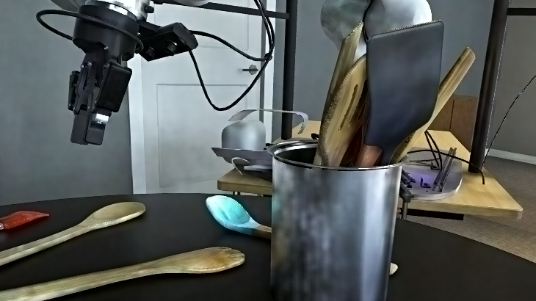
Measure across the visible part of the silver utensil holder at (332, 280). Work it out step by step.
Actual size ≈ 12.4 cm
Opposite edges: (271, 223), (393, 242)
Size in pixels = √((393 − 271)² + (242 − 223)²) = 123 px
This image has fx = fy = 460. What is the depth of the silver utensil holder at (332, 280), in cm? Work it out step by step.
Distance from the camera = focal length × actual size / size in pixels = 460 × 12.4 / 123 = 46.4 cm
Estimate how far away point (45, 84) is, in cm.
211.4
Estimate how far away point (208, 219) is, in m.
0.710
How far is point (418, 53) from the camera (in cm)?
35.8
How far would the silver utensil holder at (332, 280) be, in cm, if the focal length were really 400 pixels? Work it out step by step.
Distance from the camera = focal length × actual size / size in pixels = 400 × 12.4 / 123 = 40.3 cm
